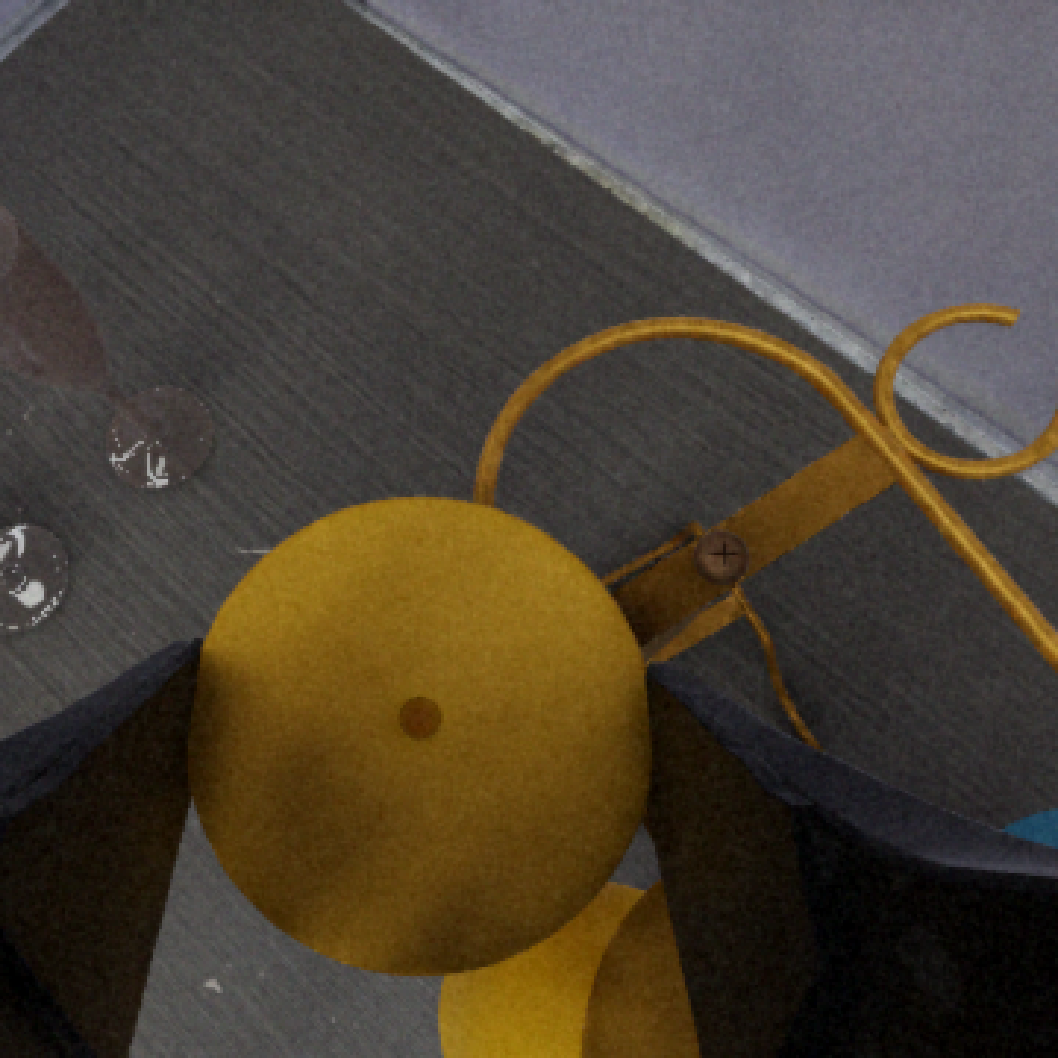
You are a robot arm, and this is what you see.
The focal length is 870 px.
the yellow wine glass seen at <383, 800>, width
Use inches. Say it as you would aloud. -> Three inches.
